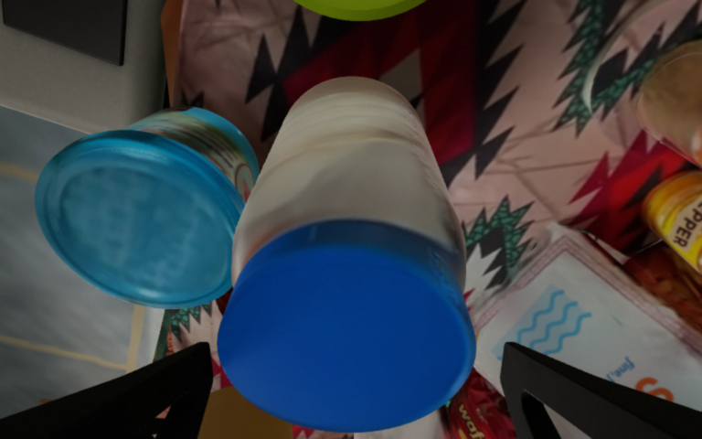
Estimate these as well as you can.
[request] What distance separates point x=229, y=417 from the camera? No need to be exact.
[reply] approximately 14 inches
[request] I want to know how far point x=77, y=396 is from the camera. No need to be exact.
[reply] approximately 3 inches
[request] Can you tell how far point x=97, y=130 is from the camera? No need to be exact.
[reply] approximately 24 inches
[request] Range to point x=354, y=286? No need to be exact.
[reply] approximately 4 inches
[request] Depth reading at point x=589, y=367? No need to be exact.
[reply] approximately 11 inches
